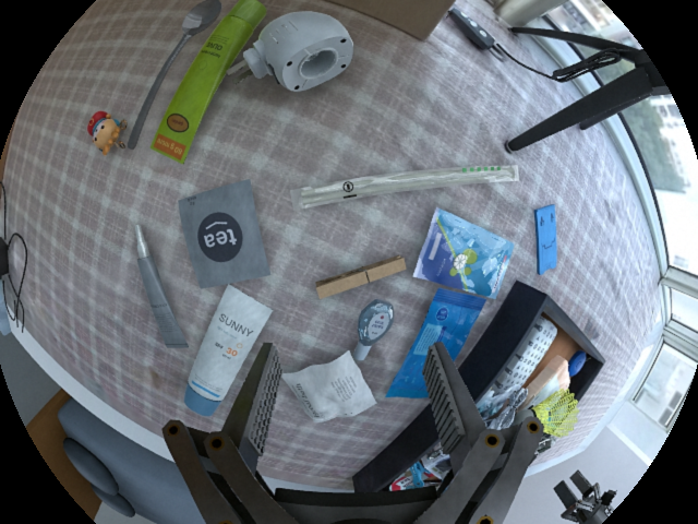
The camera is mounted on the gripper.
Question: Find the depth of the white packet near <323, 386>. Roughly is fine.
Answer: The camera is 20 centimeters from the white packet near <323, 386>.

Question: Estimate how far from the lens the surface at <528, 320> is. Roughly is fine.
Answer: About 19 centimeters.

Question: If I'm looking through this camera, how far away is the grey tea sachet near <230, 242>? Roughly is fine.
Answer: Estimated at 18 centimeters.

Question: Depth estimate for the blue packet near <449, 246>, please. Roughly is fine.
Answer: That's 20 centimeters.

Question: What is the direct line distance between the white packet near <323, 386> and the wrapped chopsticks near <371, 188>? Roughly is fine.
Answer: I'd say 17 centimeters.

